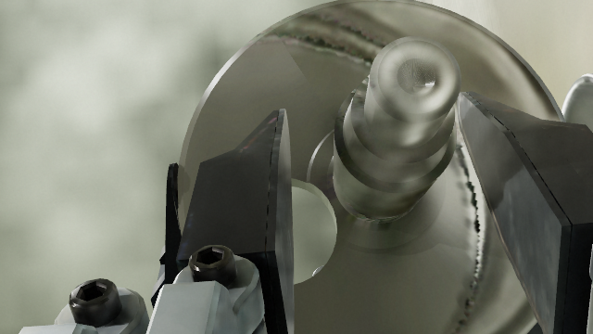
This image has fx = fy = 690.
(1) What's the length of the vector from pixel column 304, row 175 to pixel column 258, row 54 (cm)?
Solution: 3cm.
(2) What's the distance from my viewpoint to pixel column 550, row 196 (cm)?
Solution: 9cm.
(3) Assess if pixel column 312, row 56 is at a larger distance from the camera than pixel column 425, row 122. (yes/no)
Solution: Yes.
